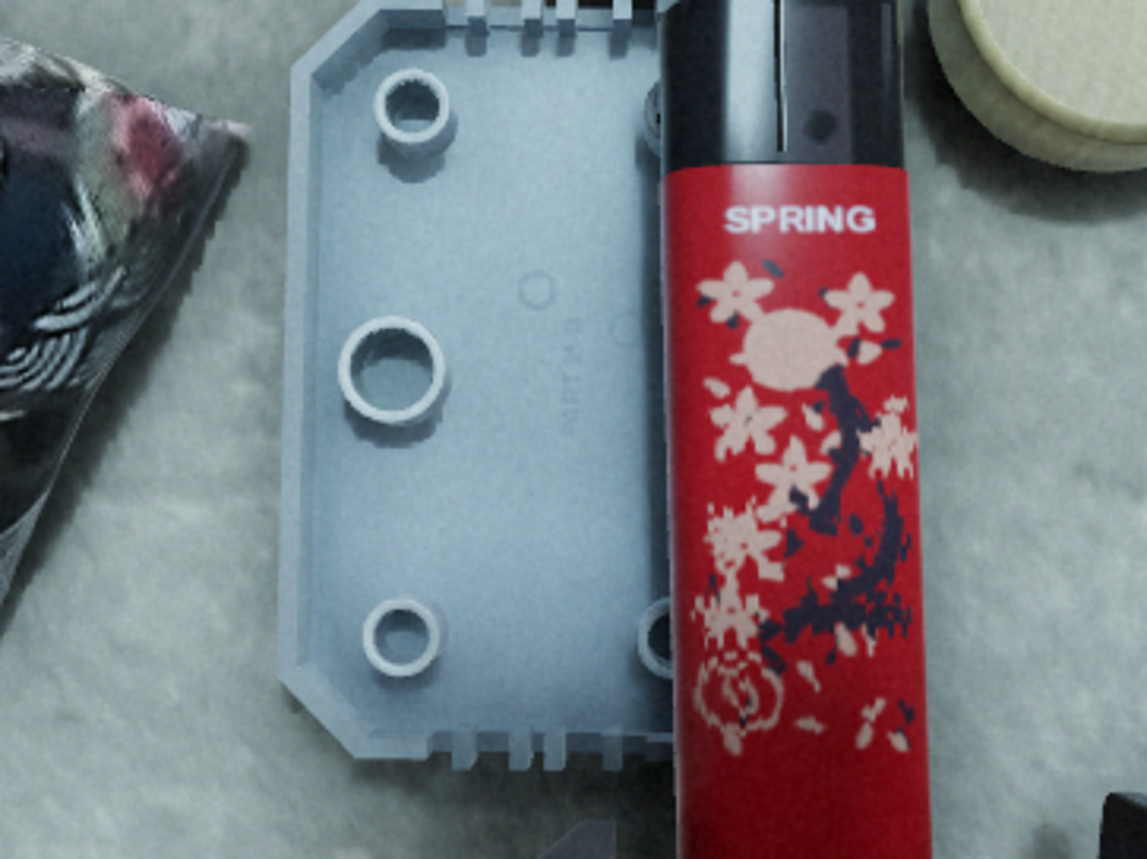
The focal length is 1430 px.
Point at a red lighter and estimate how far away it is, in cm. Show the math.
Location: (826, 184)
Edges: (667, 496), (918, 487)
Size in pixels = √((918 - 667)² + (496 - 487)²) = 251 px
Real size ≈ 2.0 cm
Distance = focal length · real size / size in pixels = 1430 · 2.0 / 251 = 11.4 cm
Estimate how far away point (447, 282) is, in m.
0.131
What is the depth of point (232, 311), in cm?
13.3
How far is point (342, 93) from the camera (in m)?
0.131
